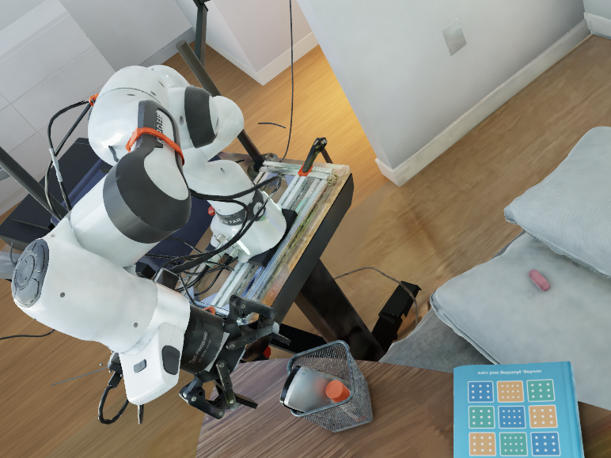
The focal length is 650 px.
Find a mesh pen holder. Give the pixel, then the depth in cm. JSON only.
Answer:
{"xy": [363, 396], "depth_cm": 95.3}

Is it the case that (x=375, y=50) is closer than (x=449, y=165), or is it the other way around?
(x=375, y=50)

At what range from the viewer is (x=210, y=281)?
5.590ft

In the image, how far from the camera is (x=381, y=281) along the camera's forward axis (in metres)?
2.453

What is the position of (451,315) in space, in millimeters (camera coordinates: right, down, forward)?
(326, 192, 1436)

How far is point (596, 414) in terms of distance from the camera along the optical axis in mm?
838

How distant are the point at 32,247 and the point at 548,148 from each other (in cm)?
223.6

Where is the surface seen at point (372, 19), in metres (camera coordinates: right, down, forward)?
(0.241, -0.755, 2.283)

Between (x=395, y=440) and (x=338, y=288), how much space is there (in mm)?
874

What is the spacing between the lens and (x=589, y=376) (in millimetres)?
1169

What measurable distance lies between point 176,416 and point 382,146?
4.294 feet

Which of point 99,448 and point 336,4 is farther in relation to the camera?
point 99,448

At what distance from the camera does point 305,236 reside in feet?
5.436

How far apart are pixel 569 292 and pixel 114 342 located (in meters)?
0.936

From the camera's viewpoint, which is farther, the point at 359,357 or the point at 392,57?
the point at 392,57

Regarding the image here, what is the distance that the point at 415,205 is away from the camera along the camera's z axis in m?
2.626

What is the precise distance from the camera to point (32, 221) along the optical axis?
2.068 m

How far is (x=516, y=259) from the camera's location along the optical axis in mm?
1411
